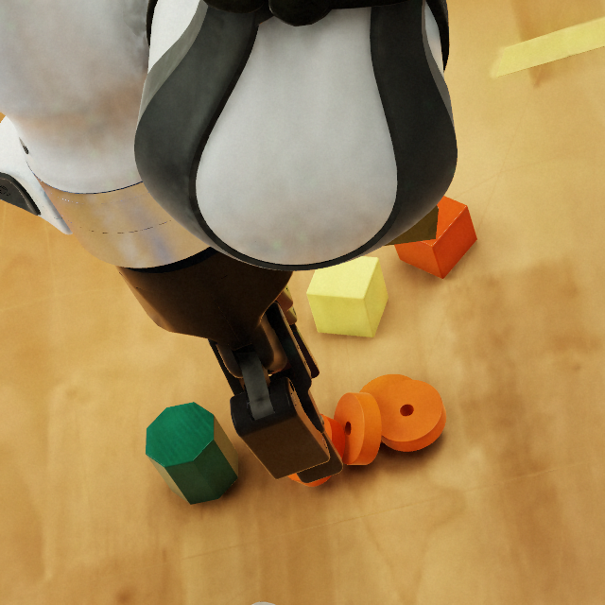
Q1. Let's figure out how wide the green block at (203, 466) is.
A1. 4.0cm

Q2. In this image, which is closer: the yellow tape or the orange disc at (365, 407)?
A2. the orange disc

